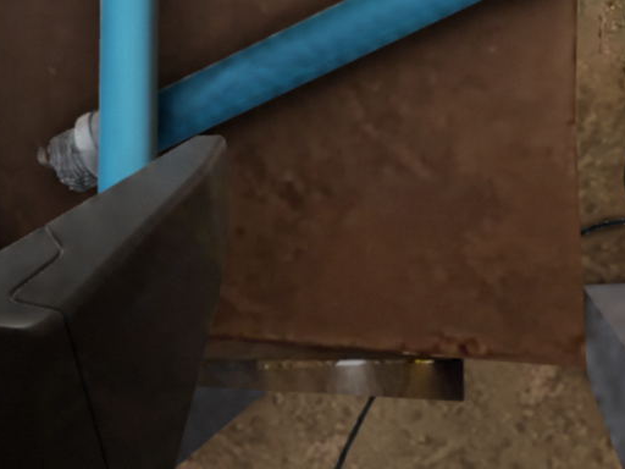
Operator: How far to the left or right of where the gripper is pointing is the spot at pixel (250,33), in cm?
Robot: 5.2 cm to the left
Operator: How far to the left or right of where the gripper is pointing is the spot at pixel (44,60), in cm?
Robot: 14.2 cm to the left
Operator: How far to the left or right of where the gripper is pointing is the spot at pixel (534,117), in cm?
Robot: 5.7 cm to the right
